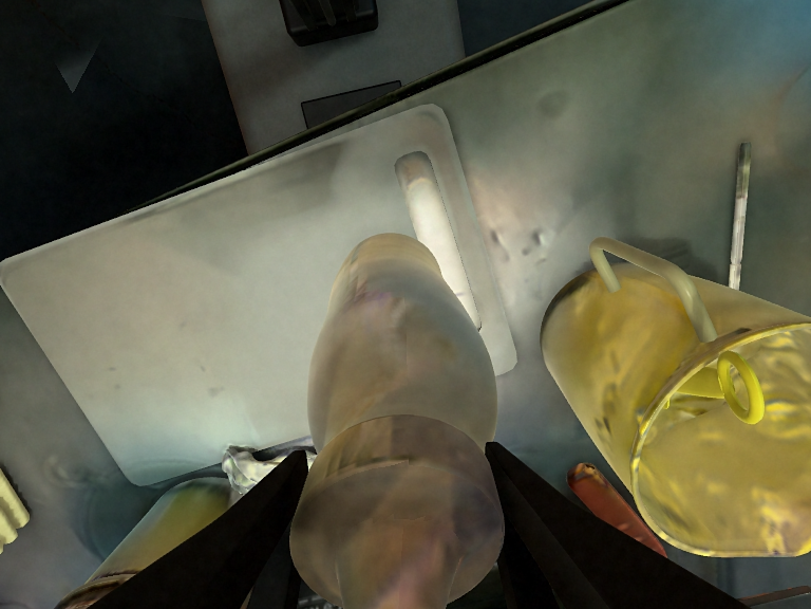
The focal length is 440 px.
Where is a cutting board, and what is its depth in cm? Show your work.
Location: (200, 334)
Edge pixels: (216, 180), (302, 436)
Span in pixels = √((302 − 216)² + (436 − 180)²) = 270 px
Physical span ≈ 19.9 cm
Distance = focal length × physical span ÷ span in pixels = 440 × 19.9 ÷ 270 = 32.4 cm
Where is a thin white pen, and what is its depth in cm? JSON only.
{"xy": [736, 248], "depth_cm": 31.8}
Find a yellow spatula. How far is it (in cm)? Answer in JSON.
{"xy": [705, 386], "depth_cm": 18.8}
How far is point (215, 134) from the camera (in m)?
1.050
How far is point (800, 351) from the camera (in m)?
0.245
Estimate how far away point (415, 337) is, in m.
0.119
